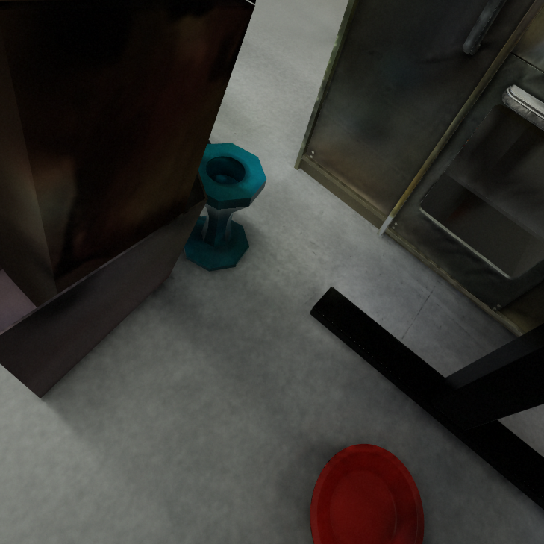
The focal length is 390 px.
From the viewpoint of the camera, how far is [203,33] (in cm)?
29.0

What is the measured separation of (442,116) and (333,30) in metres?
1.013

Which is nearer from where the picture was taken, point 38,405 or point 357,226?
point 38,405

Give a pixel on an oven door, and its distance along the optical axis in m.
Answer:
(530,222), 0.658 m

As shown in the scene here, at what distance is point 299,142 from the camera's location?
1030mm

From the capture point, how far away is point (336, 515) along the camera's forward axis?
587 mm

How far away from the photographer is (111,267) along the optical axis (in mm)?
471

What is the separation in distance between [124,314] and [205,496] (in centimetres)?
30.5

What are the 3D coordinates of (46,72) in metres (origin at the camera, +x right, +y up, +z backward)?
(-0.151, 0.135, -0.265)

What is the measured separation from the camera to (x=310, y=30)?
1.377 m

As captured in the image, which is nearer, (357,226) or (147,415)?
(147,415)

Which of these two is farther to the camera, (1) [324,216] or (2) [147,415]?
(1) [324,216]

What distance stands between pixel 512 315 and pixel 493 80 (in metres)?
0.494

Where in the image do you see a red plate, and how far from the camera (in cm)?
(373, 492), 60.9 cm

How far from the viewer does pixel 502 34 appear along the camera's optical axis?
51.3 cm

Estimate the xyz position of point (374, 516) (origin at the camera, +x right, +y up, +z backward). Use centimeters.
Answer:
(15.5, -35.6, -59.7)

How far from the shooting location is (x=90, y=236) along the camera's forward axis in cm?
44.9

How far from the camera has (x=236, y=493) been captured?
60.4cm

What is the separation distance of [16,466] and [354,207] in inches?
30.28
